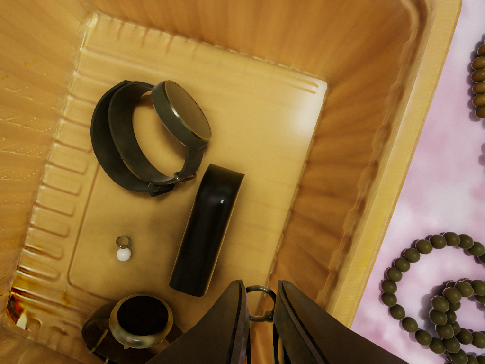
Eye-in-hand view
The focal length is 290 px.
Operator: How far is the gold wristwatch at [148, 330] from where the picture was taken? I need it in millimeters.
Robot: 156 mm, roughly.
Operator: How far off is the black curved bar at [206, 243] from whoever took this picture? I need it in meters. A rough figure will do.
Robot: Roughly 0.15 m.
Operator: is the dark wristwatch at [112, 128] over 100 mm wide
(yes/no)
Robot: no
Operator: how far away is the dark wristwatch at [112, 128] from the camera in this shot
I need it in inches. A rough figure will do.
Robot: 6 in, roughly.
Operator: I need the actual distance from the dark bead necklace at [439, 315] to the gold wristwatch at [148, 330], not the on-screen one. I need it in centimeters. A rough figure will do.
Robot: I get 16 cm.
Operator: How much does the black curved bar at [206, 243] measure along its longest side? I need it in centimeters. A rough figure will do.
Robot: 7 cm or so.
